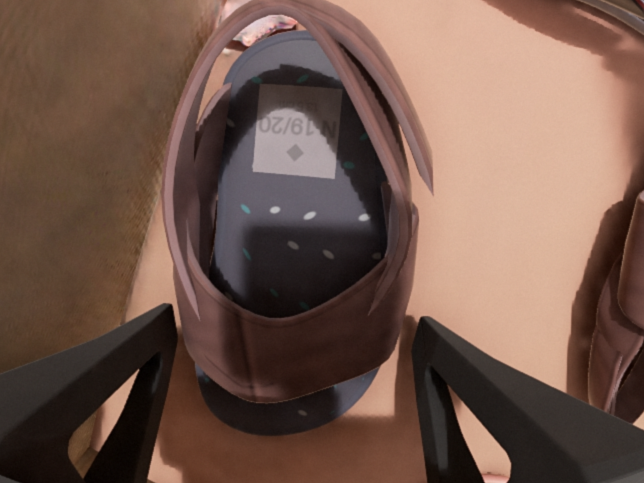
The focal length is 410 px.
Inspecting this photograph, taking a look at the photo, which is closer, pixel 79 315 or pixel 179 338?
pixel 79 315

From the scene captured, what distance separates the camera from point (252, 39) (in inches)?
4.50

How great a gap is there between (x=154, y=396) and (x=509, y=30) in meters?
0.156

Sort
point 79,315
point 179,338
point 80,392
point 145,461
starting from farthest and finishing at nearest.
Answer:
1. point 179,338
2. point 79,315
3. point 145,461
4. point 80,392

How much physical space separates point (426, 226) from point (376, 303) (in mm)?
47

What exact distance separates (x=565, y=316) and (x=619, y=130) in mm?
72

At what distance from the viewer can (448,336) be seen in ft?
0.317

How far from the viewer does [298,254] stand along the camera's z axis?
122 millimetres

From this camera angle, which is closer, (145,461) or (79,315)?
(145,461)

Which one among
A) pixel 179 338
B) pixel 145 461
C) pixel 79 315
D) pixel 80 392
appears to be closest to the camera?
pixel 80 392

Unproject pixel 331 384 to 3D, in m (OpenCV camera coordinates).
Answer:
(0.003, 0.038, 0.105)

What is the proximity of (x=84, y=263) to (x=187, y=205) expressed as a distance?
36 millimetres

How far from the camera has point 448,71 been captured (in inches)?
4.71

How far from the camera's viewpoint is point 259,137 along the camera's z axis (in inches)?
4.52

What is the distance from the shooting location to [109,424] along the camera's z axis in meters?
0.158

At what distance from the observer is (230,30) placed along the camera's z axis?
0.233 ft

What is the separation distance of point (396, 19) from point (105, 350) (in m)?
0.124

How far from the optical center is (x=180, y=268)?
92mm

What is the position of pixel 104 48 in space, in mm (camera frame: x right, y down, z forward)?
(-46, -41, 72)

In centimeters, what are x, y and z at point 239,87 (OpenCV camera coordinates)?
(-2.4, -4.5, 11.2)

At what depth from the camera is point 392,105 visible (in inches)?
3.00

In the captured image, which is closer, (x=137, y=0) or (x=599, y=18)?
(x=137, y=0)

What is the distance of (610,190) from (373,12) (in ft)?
0.345
